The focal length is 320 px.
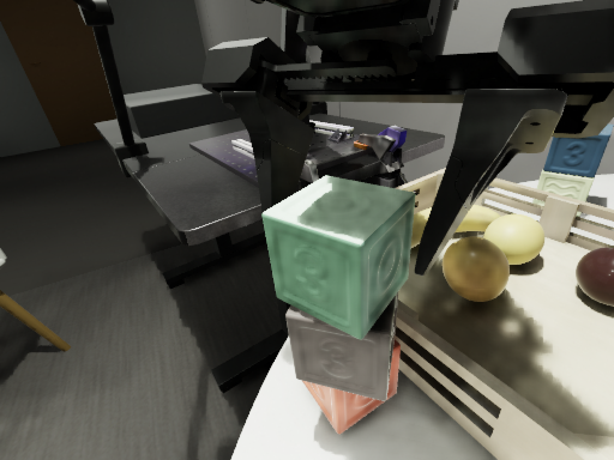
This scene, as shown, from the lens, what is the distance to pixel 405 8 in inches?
4.75

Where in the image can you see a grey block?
[315, 339]

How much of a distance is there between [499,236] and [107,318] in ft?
4.996

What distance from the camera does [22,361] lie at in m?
1.208

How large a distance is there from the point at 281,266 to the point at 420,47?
0.377 ft

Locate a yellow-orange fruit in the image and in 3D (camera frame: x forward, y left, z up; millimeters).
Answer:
[471,259], at (275, -141, -25)

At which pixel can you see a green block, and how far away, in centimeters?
(335, 262), 13.4 centimeters

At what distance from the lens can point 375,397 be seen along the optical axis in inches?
6.92

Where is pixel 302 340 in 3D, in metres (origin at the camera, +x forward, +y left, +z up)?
(0.173, 0.002, -0.060)

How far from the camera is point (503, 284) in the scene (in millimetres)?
273

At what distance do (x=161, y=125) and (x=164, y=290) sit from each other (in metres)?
0.830

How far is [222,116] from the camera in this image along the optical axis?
105.4 cm

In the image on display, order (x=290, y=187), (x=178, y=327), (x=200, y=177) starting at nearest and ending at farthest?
1. (x=290, y=187)
2. (x=200, y=177)
3. (x=178, y=327)

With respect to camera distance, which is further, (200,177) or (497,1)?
(497,1)

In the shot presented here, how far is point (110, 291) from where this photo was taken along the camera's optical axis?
1.522 m

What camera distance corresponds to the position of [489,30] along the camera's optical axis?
41.77 inches

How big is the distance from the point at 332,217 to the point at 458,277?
0.192 metres

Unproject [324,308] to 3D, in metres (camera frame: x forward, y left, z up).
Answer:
(0.154, -0.008, -0.038)

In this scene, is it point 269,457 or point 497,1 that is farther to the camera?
point 497,1

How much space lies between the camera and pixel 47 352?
4.043ft
